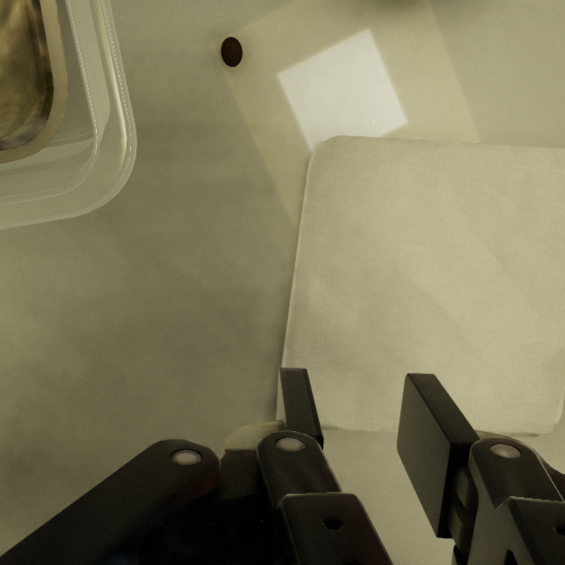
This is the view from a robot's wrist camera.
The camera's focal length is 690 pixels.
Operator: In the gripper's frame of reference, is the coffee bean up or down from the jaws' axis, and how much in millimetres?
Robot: up by 87 mm
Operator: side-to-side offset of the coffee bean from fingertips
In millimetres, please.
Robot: left by 31 mm
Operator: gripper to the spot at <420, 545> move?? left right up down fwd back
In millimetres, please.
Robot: right by 59 mm, down by 132 mm, forward by 124 mm
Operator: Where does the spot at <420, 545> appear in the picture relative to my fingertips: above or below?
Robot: below
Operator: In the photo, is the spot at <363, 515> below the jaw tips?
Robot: yes
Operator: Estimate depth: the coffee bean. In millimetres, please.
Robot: 261 mm
